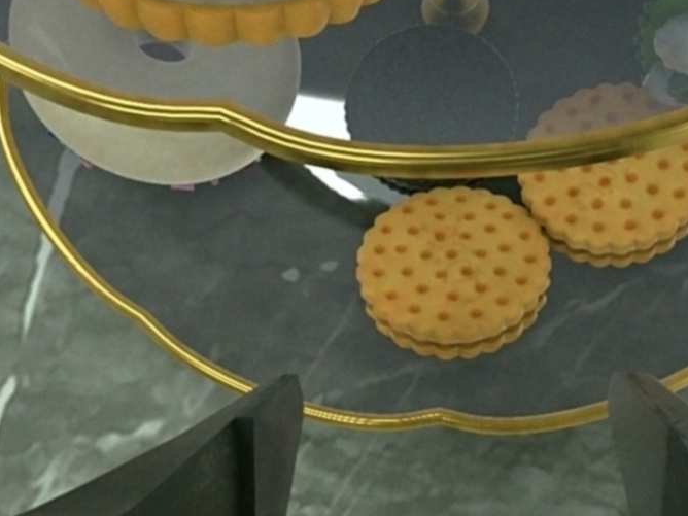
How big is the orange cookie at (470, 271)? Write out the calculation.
Actual size ≈ 4.7 cm
Opposite edges: (357, 277), (550, 268)
Size in the image = √((550 − 357)² + (277 − 268)²) = 193 px
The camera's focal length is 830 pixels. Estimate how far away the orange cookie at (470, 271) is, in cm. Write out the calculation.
Depth = focal length × actual size ÷ size in the image = 830 × 4.7 ÷ 193 = 20.2 cm
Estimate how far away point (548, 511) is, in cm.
21.5
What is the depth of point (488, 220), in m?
0.207
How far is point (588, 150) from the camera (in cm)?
8.5
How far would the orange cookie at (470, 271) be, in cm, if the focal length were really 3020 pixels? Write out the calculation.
Depth = focal length × actual size ÷ size in the image = 3020 × 4.7 ÷ 193 = 73.5 cm
